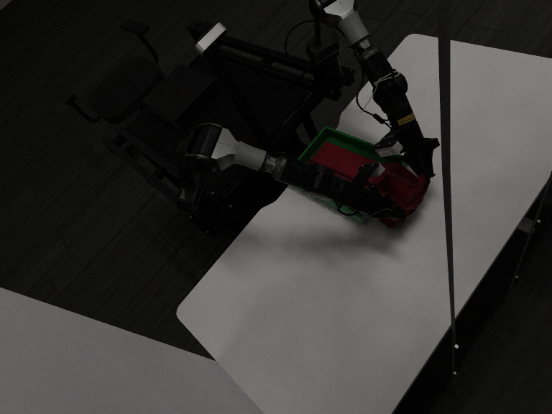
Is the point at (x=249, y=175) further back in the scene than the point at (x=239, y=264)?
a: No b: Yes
b

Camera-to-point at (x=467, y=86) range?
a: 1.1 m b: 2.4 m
a

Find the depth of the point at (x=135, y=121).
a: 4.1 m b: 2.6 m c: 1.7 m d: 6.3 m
c

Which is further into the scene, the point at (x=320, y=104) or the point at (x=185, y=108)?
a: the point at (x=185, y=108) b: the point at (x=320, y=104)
b

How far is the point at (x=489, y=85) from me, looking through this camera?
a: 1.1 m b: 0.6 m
a

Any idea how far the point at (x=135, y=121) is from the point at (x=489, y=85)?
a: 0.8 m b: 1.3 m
b

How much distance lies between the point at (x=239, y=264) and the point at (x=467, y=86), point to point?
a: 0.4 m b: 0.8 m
b

